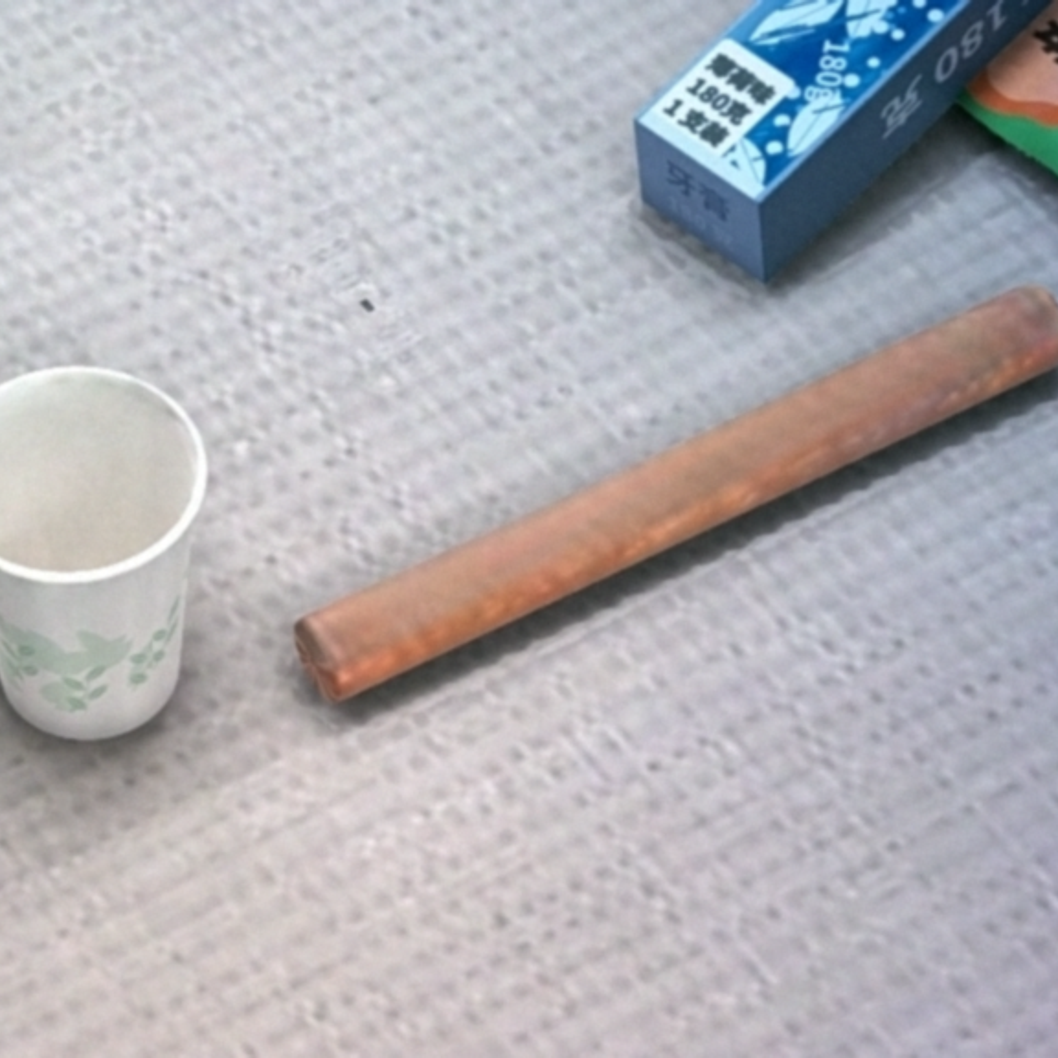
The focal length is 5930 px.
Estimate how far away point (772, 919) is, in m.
1.59
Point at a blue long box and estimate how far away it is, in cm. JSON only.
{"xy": [829, 83], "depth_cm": 170.4}
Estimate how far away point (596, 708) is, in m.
1.63
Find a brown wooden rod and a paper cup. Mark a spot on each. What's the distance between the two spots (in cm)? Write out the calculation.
Brown wooden rod: pixel (335, 647), depth ≈ 161.8 cm
Paper cup: pixel (90, 489), depth ≈ 163.1 cm
Difference across the image ≈ 8.0 cm
Depth difference = 163.1 - 161.8 = 1.3 cm
Total distance = √(difference across the image² + depth difference²) = √(8.0² + 1.3²) = 8.1 cm
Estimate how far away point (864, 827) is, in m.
1.60
